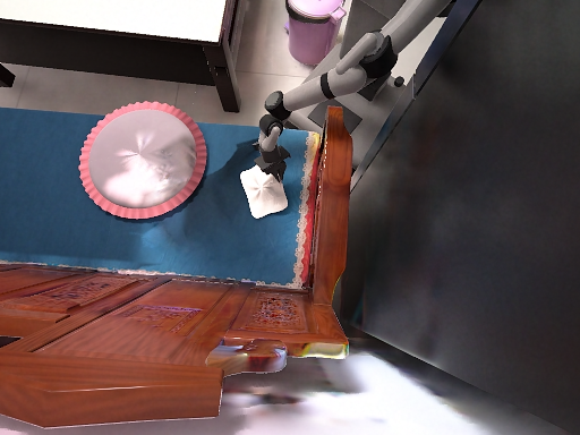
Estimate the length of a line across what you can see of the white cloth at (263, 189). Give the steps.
Real size ≈ 13.1 cm
Edges: (246, 195), (282, 183)
Size in the image = sqrt((282 - 246)^2 + (195 - 183)^2) = 38 px
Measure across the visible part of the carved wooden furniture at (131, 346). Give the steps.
Real size ≈ 51.4 cm
Edges: (4, 346), (348, 346)
Size in the image = 348 - 4 = 344 px
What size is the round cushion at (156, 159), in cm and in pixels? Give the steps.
Real size ≈ 43.6 cm
Edges: (79, 159), (205, 159)
Size in the image = 205 - 79 = 126 px
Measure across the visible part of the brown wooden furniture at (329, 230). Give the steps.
Real size ≈ 55.2 cm
Edges: (325, 304), (338, 106)
Size in the image = sqrt((338 - 325)^2 + (304 - 106)^2) = 198 px
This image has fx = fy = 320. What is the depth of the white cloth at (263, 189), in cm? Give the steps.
Depth = focal length * real size / size in the image = 320 * 13.1 / 38 = 110.3 cm
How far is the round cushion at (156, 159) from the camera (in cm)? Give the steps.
Depth = focal length * real size / size in the image = 320 * 43.6 / 126 = 110.7 cm
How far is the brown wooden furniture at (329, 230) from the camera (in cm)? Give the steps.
Depth = focal length * real size / size in the image = 320 * 55.2 / 198 = 89.2 cm
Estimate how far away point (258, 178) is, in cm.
107.4
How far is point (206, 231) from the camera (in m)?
1.068
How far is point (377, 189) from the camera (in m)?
0.962
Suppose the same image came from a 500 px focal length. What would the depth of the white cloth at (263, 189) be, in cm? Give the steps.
Depth = focal length * real size / size in the image = 500 * 13.1 / 38 = 172.4 cm
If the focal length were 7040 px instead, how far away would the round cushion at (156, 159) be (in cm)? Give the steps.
Depth = focal length * real size / size in the image = 7040 * 43.6 / 126 = 2436.1 cm
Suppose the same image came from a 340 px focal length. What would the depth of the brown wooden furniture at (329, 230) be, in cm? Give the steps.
Depth = focal length * real size / size in the image = 340 * 55.2 / 198 = 94.8 cm
